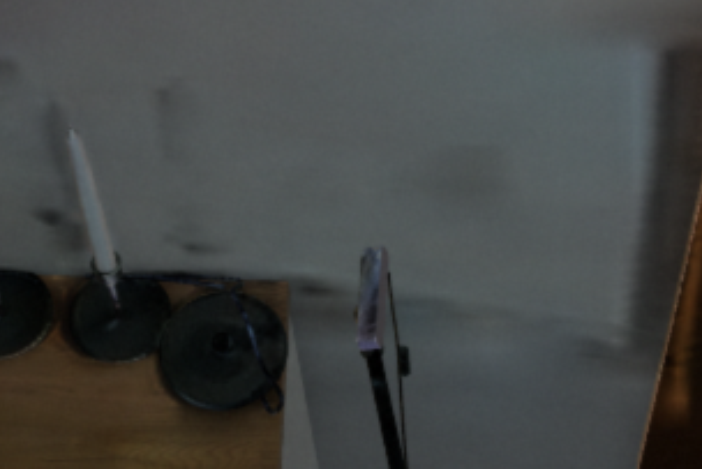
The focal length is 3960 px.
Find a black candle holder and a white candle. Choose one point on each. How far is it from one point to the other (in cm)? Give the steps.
Black candle holder: pixel (121, 308), depth ≈ 448.7 cm
White candle: pixel (93, 227), depth ≈ 428.1 cm
Gap across the image ≈ 10.5 cm
Depth gap = 448.7 - 428.1 = 20.6 cm
Total distance = sqrt(gap across the image^2 + depth gap^2) = sqrt(10.5^2 + 20.6^2) = 23.1 cm
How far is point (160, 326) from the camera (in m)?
4.50
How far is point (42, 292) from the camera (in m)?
4.53
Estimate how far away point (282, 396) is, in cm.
442.4
